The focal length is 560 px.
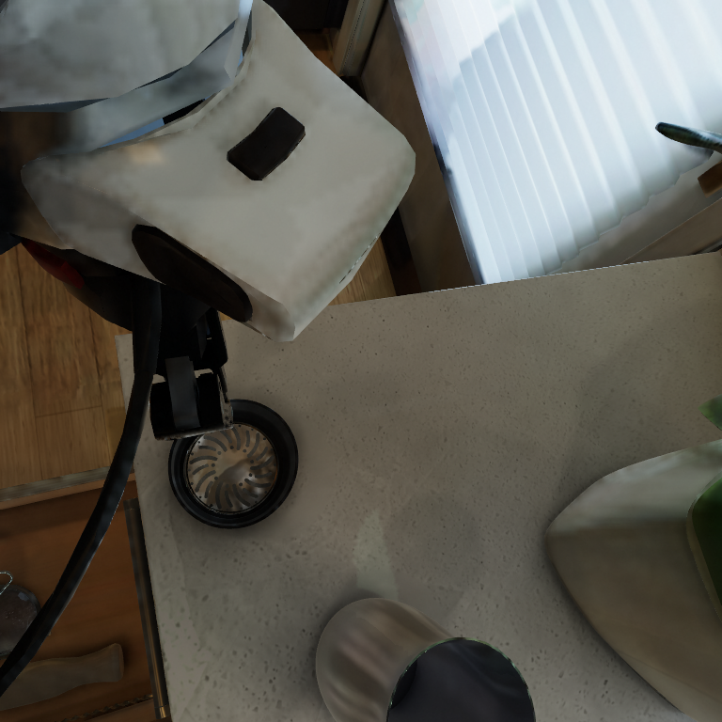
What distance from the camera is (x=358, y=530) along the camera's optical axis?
43.5 cm

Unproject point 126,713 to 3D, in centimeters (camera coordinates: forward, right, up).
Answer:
(60.0, -25.1, -37.6)

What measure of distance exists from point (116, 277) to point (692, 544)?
296 millimetres

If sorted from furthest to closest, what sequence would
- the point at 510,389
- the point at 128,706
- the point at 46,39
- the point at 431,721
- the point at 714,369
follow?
the point at 128,706 → the point at 714,369 → the point at 510,389 → the point at 431,721 → the point at 46,39

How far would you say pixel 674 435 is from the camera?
535 millimetres

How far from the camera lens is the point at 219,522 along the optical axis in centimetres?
39.6

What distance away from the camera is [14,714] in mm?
597

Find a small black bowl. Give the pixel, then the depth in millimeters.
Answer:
[277, 429], 421 millimeters

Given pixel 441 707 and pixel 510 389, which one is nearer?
pixel 441 707

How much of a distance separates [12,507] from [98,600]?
0.146 metres

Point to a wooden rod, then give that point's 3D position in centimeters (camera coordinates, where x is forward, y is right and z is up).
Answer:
(44,682), at (57.9, -32.6, -33.2)

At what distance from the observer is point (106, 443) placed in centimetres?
125.2

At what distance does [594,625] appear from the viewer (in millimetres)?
452

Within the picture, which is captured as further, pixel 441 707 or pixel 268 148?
pixel 441 707

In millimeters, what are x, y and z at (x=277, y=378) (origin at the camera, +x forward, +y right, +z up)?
(452, -67, -14)

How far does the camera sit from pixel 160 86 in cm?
11.6

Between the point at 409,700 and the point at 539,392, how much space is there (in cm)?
27.2

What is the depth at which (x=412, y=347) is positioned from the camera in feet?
1.610

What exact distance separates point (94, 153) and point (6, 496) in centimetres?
57.5
